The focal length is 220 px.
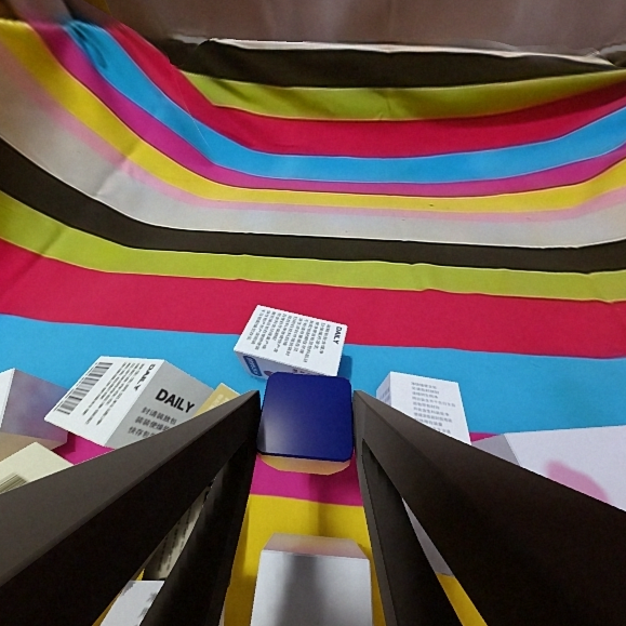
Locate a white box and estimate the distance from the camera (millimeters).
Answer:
(265,353), 140 millimeters

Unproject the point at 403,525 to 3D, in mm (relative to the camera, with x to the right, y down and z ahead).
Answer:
(19, 47, 44)

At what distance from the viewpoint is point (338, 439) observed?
0.192 feet

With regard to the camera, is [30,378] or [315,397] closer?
[315,397]

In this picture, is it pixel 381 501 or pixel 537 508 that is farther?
pixel 381 501

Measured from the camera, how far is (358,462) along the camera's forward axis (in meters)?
0.059

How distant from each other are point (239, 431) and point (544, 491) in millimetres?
50

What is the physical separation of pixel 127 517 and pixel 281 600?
10.6 cm

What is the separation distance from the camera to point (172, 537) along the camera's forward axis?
97 millimetres

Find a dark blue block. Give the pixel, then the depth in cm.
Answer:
(318, 420), 6.2 cm

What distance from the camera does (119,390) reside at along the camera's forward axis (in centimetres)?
10.8

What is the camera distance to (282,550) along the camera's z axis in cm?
8.6

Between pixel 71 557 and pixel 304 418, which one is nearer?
pixel 71 557

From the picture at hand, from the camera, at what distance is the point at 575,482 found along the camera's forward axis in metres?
0.106

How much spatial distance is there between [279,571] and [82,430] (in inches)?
4.13

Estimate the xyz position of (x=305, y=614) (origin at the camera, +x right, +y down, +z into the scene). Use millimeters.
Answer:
(-3, 114, 75)

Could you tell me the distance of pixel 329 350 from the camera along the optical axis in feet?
0.466

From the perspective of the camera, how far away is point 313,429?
0.060 meters

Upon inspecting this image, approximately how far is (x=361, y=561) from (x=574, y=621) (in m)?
0.112
